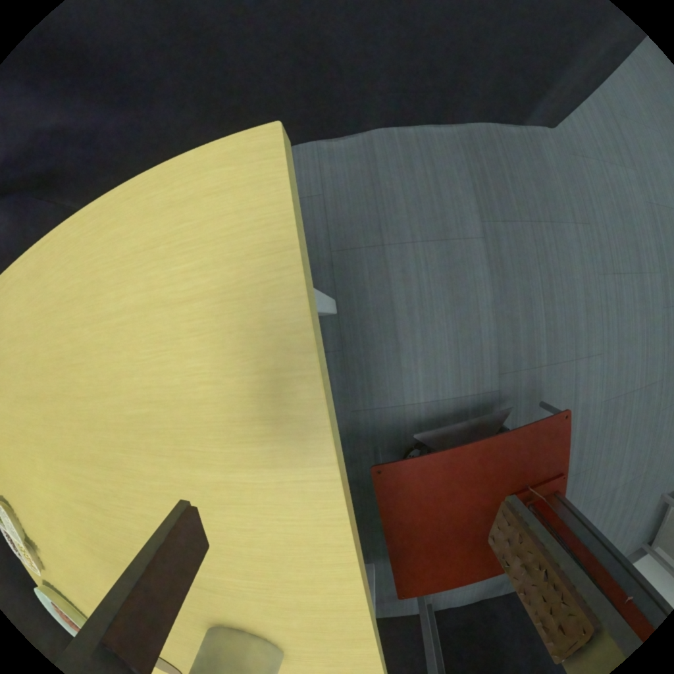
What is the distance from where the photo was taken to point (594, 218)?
78.8cm

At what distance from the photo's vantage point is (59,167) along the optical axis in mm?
506

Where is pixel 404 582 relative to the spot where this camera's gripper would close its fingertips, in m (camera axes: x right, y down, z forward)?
(0.203, 0.692, 0.608)

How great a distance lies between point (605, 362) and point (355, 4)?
1339 millimetres

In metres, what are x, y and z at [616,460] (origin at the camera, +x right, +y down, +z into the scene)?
(1.257, 0.555, 0.839)

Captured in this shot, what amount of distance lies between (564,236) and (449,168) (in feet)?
1.596

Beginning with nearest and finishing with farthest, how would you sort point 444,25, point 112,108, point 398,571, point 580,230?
point 444,25 < point 112,108 < point 398,571 < point 580,230

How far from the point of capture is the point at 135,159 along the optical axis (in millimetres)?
660

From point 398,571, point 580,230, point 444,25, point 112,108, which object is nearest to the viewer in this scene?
point 444,25

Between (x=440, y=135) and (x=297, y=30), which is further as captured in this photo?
(x=440, y=135)

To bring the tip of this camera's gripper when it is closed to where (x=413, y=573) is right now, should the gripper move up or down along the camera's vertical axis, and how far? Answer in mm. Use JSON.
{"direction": "down", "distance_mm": 649}

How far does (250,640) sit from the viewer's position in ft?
0.554

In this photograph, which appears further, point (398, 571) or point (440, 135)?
point (440, 135)

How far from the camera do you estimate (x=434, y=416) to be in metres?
0.898

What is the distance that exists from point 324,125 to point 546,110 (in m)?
0.796

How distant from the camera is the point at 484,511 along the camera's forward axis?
64.8 centimetres

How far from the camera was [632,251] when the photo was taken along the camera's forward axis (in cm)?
77.5

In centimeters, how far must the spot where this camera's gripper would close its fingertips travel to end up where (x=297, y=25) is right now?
74.7

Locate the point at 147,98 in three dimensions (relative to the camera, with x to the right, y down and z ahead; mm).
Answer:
(-458, -576, 451)

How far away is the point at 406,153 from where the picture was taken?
0.842 metres

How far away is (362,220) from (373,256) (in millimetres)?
119

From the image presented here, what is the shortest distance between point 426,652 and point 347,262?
1399 millimetres

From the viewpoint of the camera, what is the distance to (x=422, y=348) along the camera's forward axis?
886 mm

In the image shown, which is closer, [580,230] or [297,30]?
[297,30]

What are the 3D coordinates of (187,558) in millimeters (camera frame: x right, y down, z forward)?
(-43, 63, 61)

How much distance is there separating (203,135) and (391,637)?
81.78 inches

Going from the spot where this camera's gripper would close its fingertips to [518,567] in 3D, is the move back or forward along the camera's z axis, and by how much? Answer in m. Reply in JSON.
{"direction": "back", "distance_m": 0.020}
